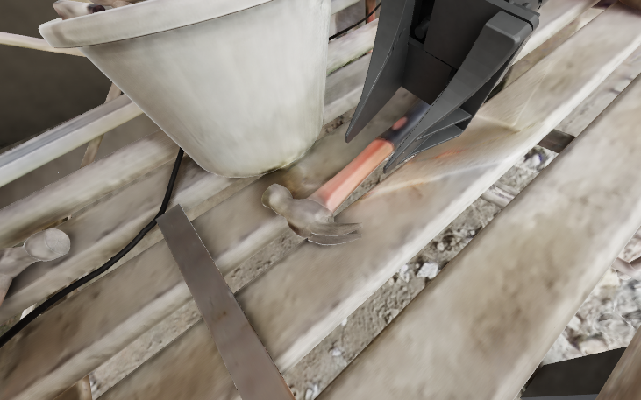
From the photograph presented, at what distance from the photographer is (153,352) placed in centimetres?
107.1

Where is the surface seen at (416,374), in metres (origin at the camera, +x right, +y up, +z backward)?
(0.060, -0.110, -0.164)

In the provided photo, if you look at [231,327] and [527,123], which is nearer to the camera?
[231,327]

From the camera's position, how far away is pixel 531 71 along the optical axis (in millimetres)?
335

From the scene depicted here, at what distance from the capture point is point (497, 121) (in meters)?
0.29

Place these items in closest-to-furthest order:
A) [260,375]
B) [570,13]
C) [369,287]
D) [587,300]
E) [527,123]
[260,375] → [369,287] → [527,123] → [570,13] → [587,300]

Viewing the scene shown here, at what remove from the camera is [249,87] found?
0.653 feet

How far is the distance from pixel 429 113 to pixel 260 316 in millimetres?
194

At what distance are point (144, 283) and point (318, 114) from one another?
233 mm

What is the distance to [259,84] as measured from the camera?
20.0 cm

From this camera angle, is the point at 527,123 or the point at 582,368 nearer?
the point at 527,123

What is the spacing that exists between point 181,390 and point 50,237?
0.667 feet

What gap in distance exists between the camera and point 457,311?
183 mm

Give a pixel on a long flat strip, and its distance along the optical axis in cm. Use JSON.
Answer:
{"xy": [265, 396], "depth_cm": 15.9}

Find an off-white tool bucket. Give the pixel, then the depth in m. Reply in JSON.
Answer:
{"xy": [170, 51], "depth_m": 0.166}

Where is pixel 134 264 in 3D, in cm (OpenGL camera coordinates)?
(-17.6, -6.1, -24.2)

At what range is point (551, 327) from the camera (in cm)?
17.1

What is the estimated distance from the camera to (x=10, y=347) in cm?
20.7

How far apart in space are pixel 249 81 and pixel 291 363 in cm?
20.7
